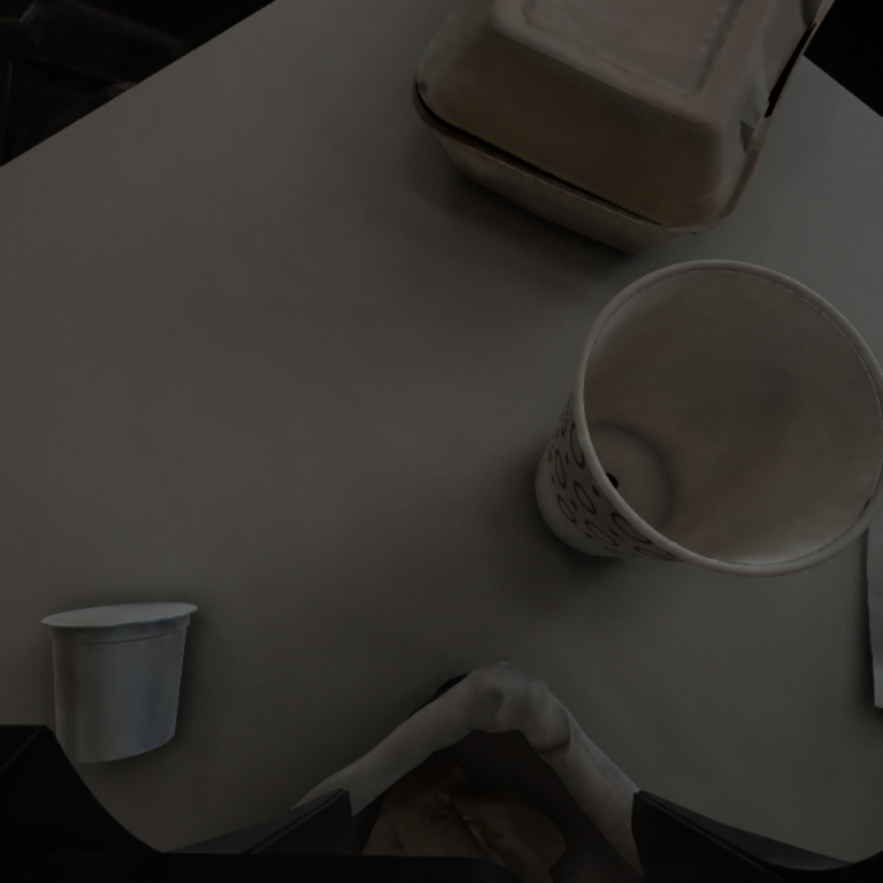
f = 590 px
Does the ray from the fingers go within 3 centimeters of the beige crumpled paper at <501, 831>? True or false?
false

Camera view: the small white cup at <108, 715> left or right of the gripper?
left

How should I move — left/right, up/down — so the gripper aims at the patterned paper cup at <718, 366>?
8 centimeters right, 9 centimeters up

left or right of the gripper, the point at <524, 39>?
right

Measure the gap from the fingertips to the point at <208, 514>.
~17 centimeters

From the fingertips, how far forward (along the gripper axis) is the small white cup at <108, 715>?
~4 centimeters

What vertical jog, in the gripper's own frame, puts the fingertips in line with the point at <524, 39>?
20 centimeters up

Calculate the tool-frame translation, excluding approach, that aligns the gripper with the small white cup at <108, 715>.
12 centimeters left, 2 centimeters down

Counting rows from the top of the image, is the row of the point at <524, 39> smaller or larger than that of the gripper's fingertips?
smaller

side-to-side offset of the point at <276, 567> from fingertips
9 centimeters left

